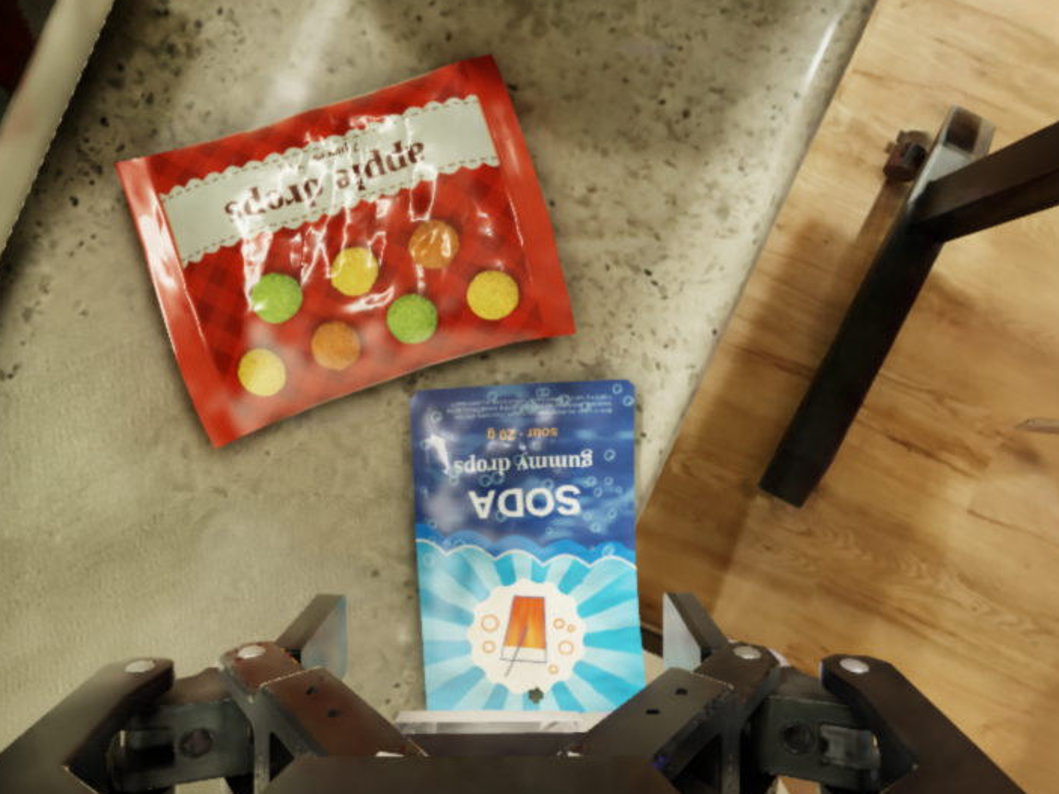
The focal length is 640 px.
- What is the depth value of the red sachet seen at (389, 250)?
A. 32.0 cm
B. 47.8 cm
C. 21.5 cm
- C
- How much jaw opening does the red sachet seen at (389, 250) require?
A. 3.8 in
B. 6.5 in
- A
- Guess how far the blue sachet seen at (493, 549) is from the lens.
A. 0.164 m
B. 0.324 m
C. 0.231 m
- C
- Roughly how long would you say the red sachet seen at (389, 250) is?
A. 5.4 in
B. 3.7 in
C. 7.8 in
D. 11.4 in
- A
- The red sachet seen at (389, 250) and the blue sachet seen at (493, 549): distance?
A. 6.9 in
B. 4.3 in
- B
